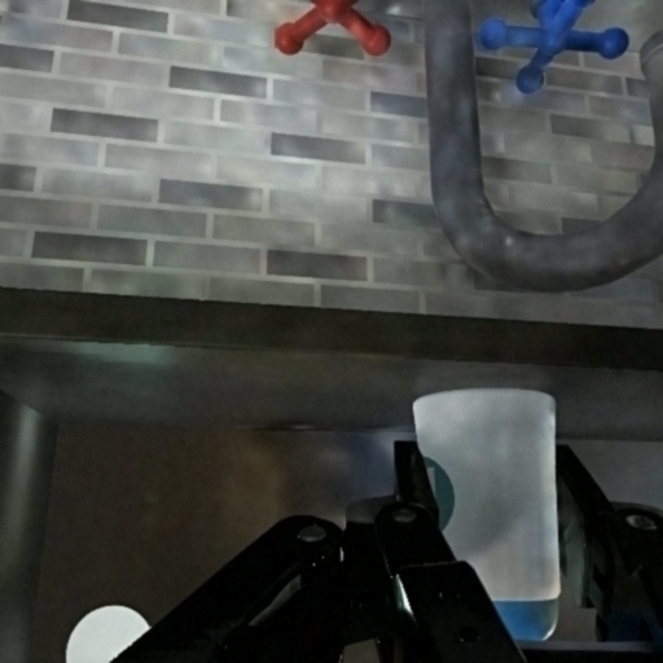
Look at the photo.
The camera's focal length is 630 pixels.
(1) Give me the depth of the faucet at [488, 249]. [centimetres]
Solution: 20.3 centimetres
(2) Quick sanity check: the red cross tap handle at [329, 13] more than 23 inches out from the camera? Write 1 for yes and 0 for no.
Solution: 0
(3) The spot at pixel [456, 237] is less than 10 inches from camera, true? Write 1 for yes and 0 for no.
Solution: 1
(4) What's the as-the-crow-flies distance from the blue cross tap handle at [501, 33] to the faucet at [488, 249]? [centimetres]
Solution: 9.9 centimetres
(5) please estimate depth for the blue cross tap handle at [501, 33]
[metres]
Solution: 0.244 metres
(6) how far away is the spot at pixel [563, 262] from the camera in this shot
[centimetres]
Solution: 19.0 centimetres
